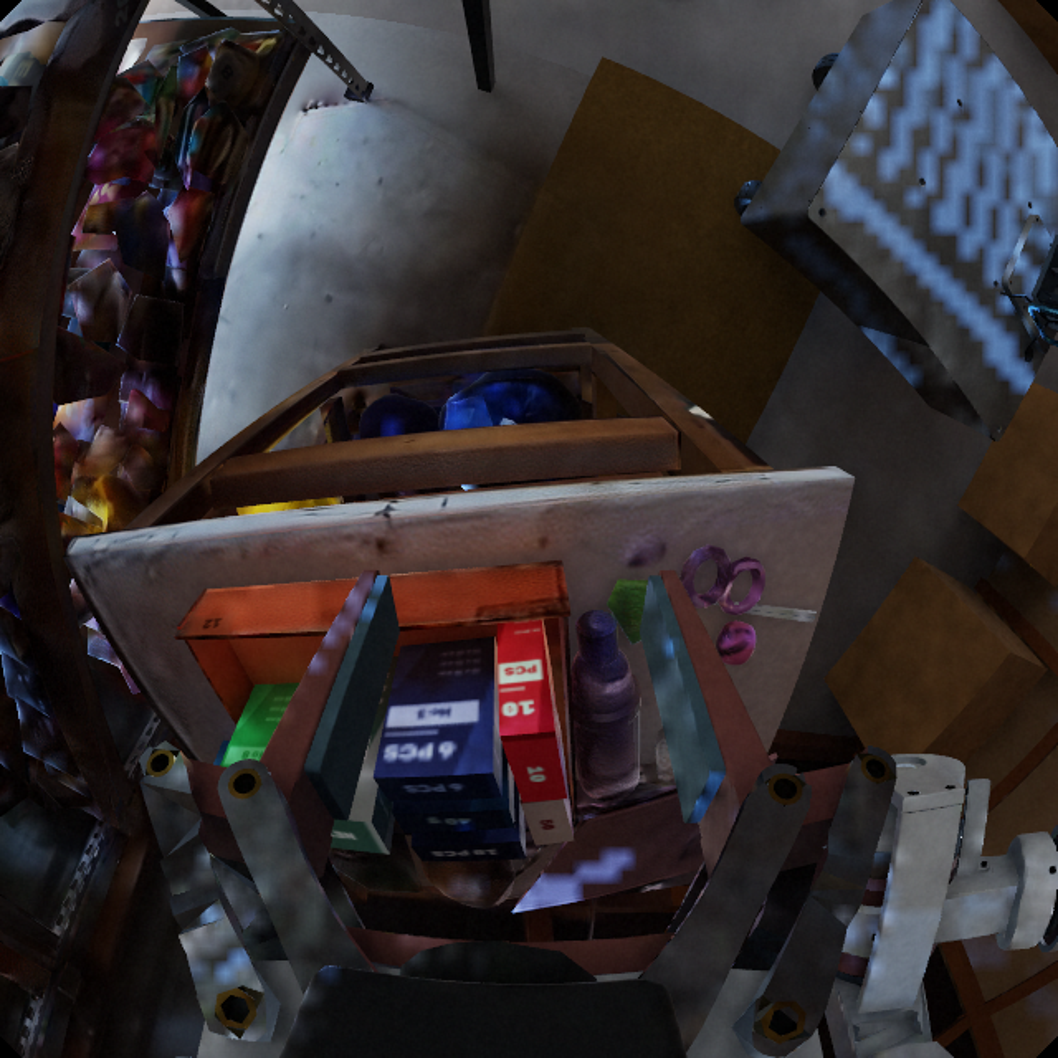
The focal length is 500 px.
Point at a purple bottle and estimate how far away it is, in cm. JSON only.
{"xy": [614, 713], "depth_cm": 26.3}
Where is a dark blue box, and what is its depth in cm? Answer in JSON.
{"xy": [445, 690], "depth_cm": 23.7}
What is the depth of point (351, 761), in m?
0.089
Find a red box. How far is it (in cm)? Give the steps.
Position in the image: (528, 718)
Edge pixels: (499, 715), (555, 708)
Span in pixels = √((555 - 499)² + (715 - 708)²) = 56 px
Real span ≈ 2.2 cm
Distance from the camera = focal length × real span / span in pixels = 500 × 2.2 / 56 = 19.6 cm
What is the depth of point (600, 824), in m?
0.302
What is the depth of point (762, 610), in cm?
26.8
